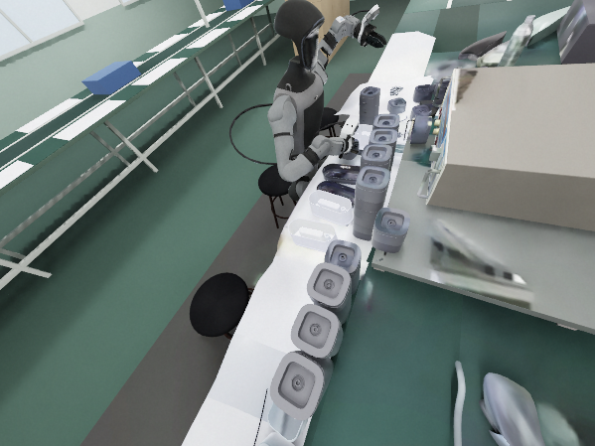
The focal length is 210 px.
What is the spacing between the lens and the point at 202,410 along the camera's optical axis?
538mm

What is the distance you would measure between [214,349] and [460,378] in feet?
4.473

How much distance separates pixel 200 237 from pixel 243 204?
492 mm

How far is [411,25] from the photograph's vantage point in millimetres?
1648

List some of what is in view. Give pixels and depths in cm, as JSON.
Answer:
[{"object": "housing", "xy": [320, 343], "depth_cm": 35.1}, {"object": "machine", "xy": [547, 128], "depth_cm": 45.2}]

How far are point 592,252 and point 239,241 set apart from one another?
1.759 m

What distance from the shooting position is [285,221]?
1.780 meters

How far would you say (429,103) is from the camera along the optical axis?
3.326 feet

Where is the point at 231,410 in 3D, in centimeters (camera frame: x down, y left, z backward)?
(47.9, 16.7, -52.3)

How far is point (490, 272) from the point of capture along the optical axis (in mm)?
464

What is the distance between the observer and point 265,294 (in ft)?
2.214

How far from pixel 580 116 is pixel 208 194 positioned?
7.742 feet

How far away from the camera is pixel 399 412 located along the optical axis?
450 millimetres

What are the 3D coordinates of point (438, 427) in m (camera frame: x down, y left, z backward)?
(0.441, -0.304, -0.423)

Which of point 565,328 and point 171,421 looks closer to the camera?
point 565,328

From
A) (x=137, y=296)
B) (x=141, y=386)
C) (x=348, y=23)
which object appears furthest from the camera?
(x=137, y=296)

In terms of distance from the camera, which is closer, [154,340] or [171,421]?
[171,421]

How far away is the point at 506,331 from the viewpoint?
48.4 cm
